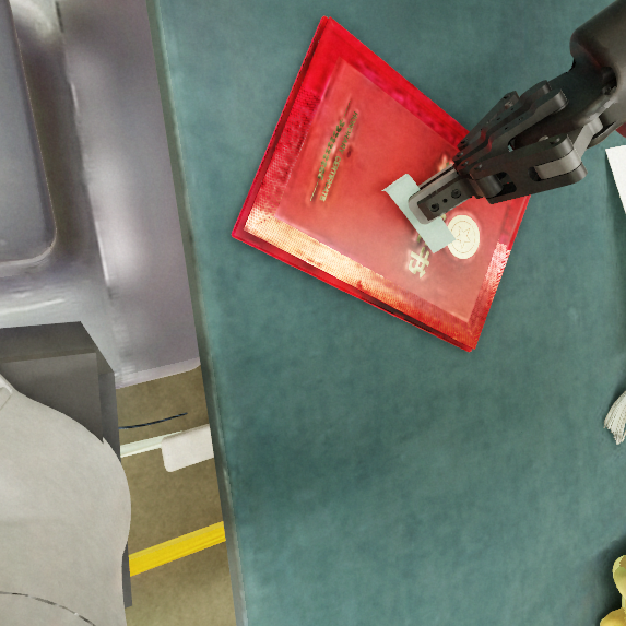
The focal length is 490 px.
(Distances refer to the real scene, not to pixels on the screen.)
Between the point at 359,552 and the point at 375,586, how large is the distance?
0.109ft

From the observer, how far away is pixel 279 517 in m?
0.329

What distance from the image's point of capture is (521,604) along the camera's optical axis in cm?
45.7

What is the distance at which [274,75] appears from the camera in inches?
11.99

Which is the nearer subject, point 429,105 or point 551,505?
point 429,105

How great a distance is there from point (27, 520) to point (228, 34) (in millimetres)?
272

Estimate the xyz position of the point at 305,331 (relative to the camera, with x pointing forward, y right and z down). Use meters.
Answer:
(0.328, -0.005, 0.012)

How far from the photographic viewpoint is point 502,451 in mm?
430

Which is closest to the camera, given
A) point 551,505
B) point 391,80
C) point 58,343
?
point 391,80

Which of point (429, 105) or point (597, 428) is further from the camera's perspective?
point (597, 428)

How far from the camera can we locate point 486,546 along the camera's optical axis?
42.9 cm

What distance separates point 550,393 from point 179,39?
0.415m

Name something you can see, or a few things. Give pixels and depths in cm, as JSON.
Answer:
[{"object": "pale curved strip", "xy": [437, 238], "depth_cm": 35.1}]

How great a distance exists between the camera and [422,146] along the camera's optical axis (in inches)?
13.92

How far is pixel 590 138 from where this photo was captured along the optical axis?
26.5cm

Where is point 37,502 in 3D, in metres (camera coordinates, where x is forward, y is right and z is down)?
(0.170, -0.097, 0.066)

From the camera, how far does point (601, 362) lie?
490mm

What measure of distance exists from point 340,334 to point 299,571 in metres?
0.166
